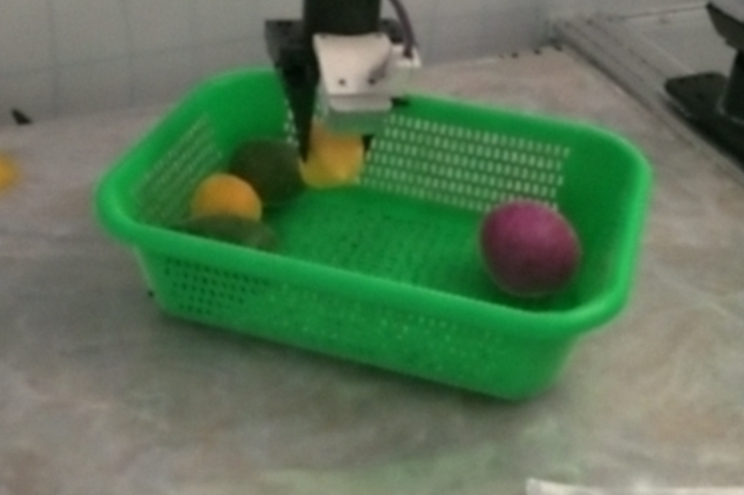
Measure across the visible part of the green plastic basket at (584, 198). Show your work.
True size ≈ 37.4 cm
Edge pixels: (106, 173), (632, 278)
Size in the image = √((632 − 106)² + (278 − 173)²) = 536 px
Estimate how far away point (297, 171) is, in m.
0.82
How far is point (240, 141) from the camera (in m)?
0.86
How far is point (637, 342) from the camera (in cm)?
73.1
